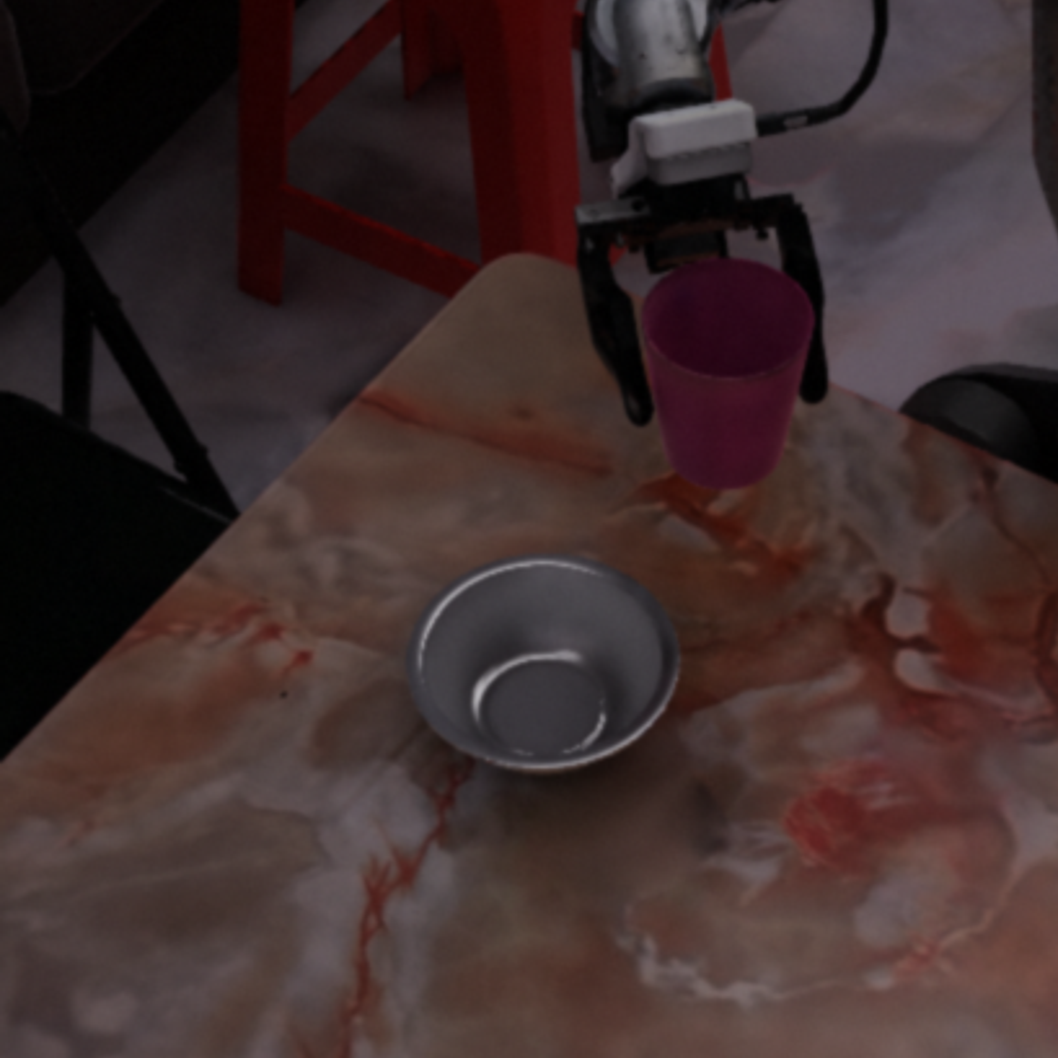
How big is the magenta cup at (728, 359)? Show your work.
Actual size ≈ 10.3 cm
Opposite edges: (728, 256), (728, 488)
Apparent size = 488 - 256 = 232 px
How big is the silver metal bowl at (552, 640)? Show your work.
Actual size ≈ 12.6 cm
Opposite edges: (406, 663), (680, 663)
Apparent size = 680 - 406 = 274 px
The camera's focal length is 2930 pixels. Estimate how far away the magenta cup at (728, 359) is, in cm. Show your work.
Distance from the camera = focal length · actual size / apparent size = 2930 · 10.3 / 232 = 130.1 cm
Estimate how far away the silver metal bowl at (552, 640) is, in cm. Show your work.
Distance from the camera = focal length · actual size / apparent size = 2930 · 12.6 / 274 = 134.7 cm
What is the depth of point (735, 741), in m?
1.378
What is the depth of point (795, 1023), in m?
1.279
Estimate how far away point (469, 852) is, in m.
1.336
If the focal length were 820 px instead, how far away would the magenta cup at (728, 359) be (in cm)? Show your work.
Distance from the camera = focal length · actual size / apparent size = 820 · 10.3 / 232 = 36.4 cm
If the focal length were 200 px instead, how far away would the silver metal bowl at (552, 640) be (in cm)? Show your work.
Distance from the camera = focal length · actual size / apparent size = 200 · 12.6 / 274 = 9.2 cm
